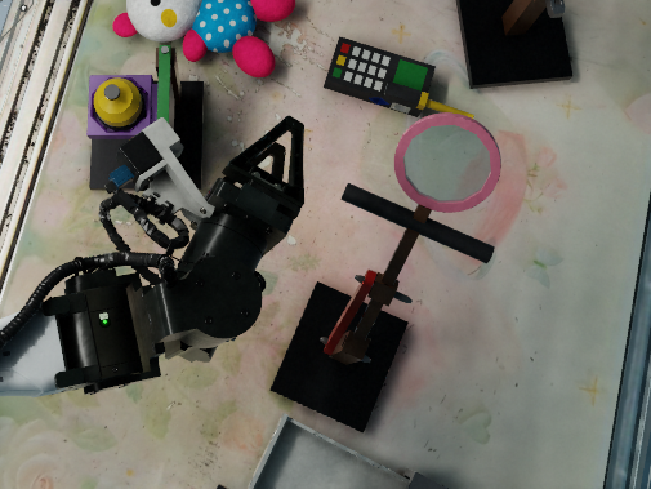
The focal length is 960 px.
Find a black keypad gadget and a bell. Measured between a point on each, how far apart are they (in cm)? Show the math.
Black keypad gadget: at (352, 63), depth: about 111.9 cm
Bell: at (116, 115), depth: about 97.9 cm
Difference across the image: about 26.5 cm
Depth difference = 111.9 - 97.9 = 14.0 cm
Distance = sqrt(difference across the image^2 + depth difference^2) = sqrt(26.5^2 + 14.0^2) = 30.0 cm
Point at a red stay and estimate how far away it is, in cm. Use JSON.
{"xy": [331, 345], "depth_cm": 100.7}
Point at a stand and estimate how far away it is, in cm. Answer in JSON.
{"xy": [517, 22], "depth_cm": 110.7}
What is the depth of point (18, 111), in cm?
113.8
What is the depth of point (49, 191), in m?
1.11
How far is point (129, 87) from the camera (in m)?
0.98
